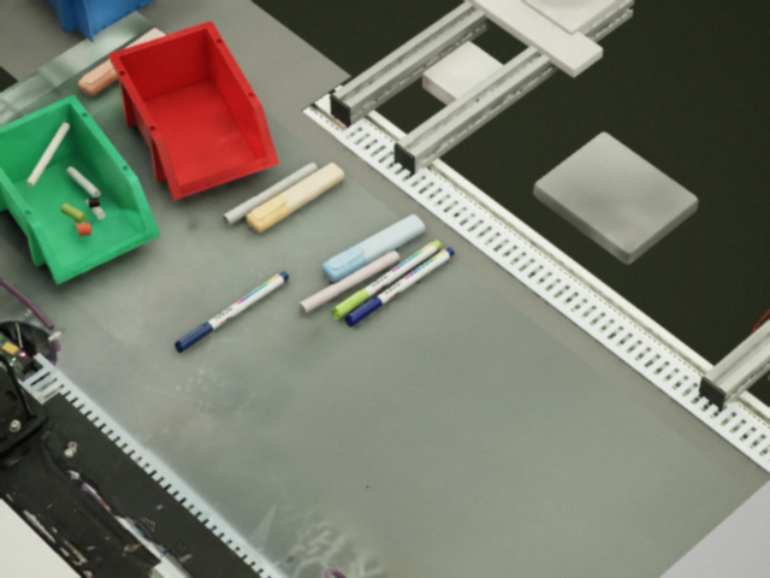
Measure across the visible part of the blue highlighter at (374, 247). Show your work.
Real span: about 12.0 cm
Edge pixels: (325, 274), (422, 222)
Span in pixels = sqrt((422 - 325)^2 + (274 - 222)^2) = 110 px
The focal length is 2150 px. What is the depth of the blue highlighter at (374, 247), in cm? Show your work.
Depth = focal length * real span / span in pixels = 2150 * 12.0 / 110 = 234.5 cm
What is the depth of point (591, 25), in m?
2.40
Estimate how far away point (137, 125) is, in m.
2.34
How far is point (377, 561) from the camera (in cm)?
199.8
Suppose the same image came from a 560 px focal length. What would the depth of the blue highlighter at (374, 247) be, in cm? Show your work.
Depth = focal length * real span / span in pixels = 560 * 12.0 / 110 = 61.1 cm
